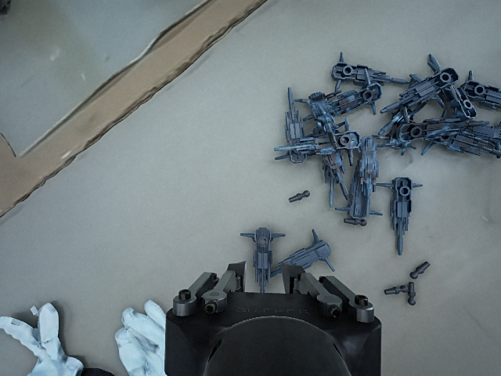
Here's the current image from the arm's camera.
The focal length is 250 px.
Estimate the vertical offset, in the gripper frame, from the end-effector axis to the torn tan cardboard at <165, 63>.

202 mm up

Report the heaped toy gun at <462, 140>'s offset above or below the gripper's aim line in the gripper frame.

115 mm up

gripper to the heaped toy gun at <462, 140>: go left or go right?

right

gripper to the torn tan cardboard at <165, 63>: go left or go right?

left

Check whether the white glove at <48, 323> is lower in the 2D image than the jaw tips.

yes

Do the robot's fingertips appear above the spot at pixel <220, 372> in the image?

yes

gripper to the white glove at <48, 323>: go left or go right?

left

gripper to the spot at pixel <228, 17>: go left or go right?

left

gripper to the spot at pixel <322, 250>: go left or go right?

right

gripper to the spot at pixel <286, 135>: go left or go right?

right

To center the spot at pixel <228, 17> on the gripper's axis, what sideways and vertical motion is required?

37 mm left, then 251 mm up

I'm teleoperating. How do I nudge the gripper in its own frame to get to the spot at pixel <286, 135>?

25 mm right, then 124 mm up, then 34 mm forward

